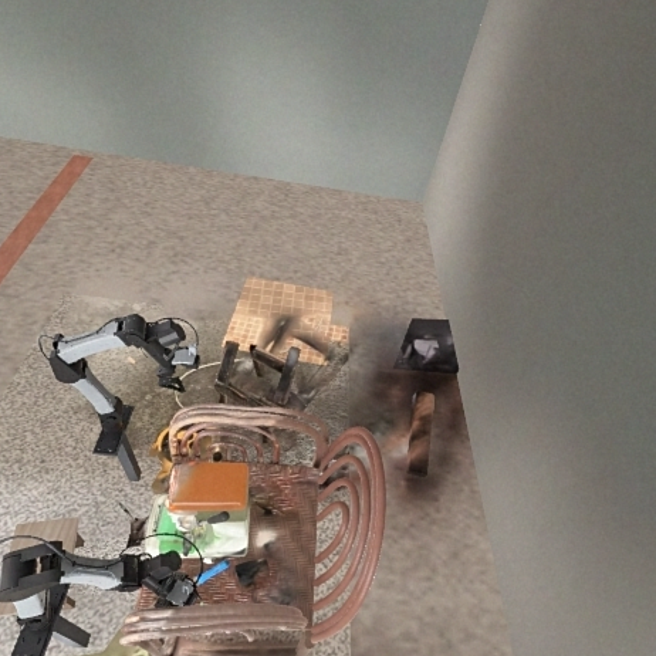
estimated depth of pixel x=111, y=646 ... 1.45 m
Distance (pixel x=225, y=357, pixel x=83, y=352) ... 0.70 m
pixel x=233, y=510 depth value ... 1.19 m
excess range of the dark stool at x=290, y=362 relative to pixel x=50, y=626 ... 0.77 m
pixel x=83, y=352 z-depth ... 1.29 m
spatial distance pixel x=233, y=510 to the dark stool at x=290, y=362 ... 0.83 m
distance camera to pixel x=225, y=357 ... 1.94 m
